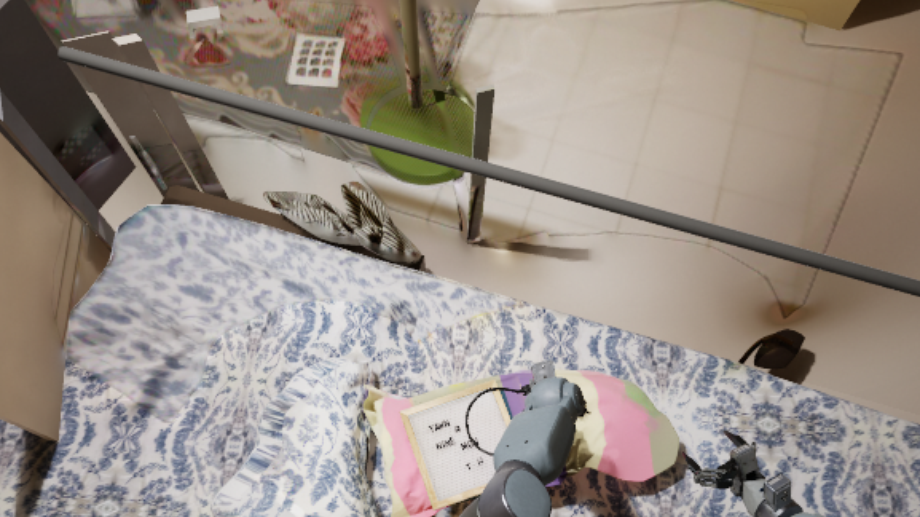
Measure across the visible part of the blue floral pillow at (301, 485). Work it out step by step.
Actual size ≈ 31.8 cm
Endpoints: (221, 489), (368, 482)
Size in pixels = √((368 - 221)² + (489 - 482)²) = 147 px
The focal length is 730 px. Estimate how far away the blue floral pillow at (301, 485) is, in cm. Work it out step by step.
Distance from the camera = focal length · actual size / size in pixels = 730 · 31.8 / 147 = 157.9 cm
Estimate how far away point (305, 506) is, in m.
1.547
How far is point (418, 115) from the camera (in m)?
2.274
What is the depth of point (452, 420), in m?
1.642
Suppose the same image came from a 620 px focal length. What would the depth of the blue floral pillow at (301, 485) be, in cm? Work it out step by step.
Distance from the camera = focal length · actual size / size in pixels = 620 · 31.8 / 147 = 134.1 cm
